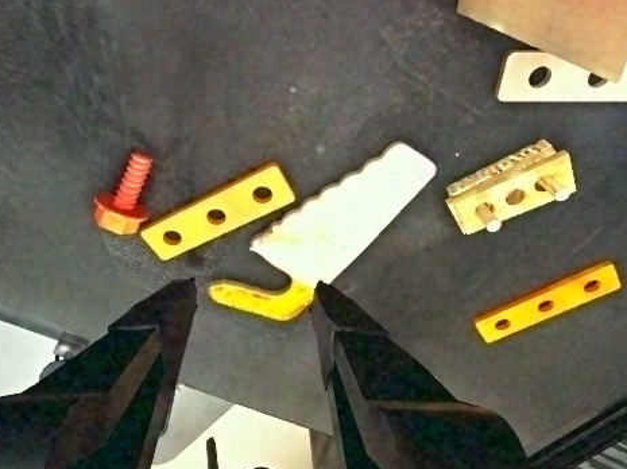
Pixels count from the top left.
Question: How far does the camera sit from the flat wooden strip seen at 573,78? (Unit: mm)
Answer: Somewhere near 262 mm.

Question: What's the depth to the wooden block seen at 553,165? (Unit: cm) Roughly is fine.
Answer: Looks like 27 cm.

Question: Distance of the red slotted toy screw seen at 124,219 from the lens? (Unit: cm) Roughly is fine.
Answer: I'd estimate 27 cm.

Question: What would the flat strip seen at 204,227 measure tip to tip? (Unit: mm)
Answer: 108 mm.

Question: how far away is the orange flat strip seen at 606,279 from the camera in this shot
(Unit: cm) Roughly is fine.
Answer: 35 cm.

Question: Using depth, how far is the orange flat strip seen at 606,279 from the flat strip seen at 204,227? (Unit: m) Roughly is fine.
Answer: Estimated: 0.31 m.

